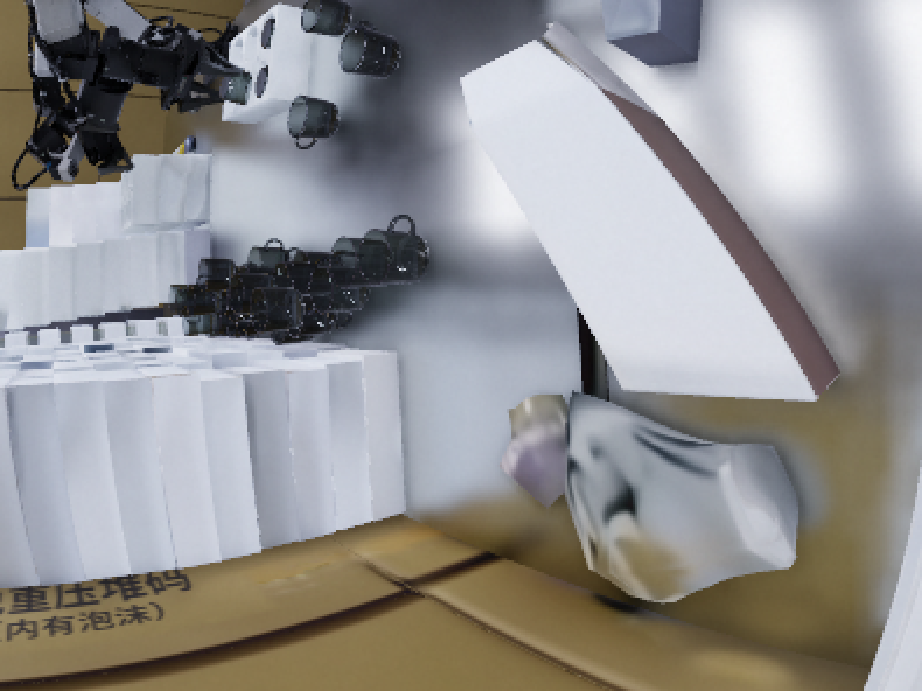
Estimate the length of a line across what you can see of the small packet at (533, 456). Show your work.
Physical size ≈ 8.0 cm
Opposite edges: (532, 494), (536, 394)
Size in pixels = sqrt((536 - 532)^2 + (494 - 394)^2) = 100 px
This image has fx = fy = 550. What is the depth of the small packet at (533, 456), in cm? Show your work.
Distance from the camera = focal length * physical size / size in pixels = 550 * 8.0 / 100 = 44.0 cm
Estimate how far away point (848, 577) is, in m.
0.226
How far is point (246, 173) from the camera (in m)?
0.919
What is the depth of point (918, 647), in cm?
8.5
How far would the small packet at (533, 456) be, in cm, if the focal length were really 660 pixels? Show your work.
Distance from the camera = focal length * physical size / size in pixels = 660 * 8.0 / 100 = 52.8 cm
